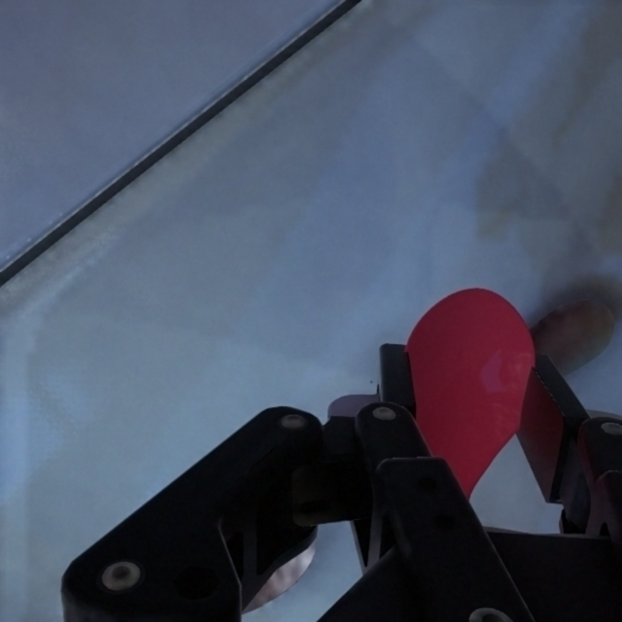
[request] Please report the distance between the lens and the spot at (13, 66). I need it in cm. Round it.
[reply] 18 centimetres from the camera.
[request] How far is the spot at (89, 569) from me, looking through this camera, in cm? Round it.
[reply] The camera is 9 centimetres from the spot at (89, 569).
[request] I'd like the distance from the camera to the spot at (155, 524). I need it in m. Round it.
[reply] 0.10 metres.
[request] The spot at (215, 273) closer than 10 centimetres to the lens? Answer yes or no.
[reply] no
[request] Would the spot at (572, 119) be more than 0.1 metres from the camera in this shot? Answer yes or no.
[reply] yes
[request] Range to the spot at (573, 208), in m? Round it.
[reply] The spot at (573, 208) sits about 0.18 metres away.
